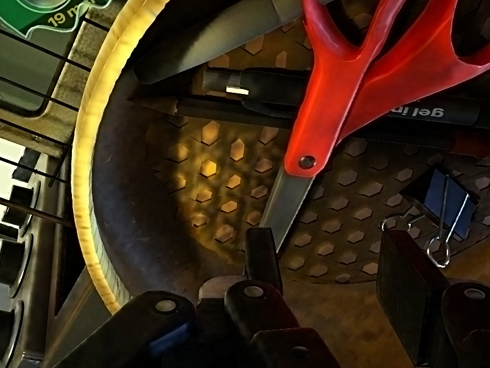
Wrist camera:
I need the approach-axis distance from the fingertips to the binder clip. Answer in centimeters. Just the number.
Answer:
8.6
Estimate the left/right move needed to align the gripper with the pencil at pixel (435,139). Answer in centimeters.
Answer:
5.9 right
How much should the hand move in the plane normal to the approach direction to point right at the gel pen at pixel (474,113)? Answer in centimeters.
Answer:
6.5 right, then 3.1 up
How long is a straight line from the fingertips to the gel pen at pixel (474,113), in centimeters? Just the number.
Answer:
9.3
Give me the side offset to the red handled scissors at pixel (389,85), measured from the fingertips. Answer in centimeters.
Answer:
2.9 right
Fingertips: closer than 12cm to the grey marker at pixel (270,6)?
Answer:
Yes
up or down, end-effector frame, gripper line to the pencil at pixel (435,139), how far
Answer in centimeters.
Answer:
1.7 up
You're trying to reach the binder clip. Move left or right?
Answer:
right
